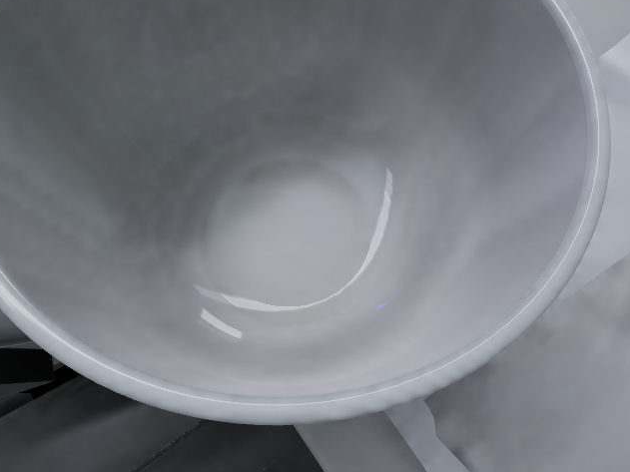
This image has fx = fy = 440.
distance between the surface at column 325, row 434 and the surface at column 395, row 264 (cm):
6.0
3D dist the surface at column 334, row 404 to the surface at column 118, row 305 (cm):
7.0
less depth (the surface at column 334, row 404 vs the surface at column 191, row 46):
surface at column 334, row 404
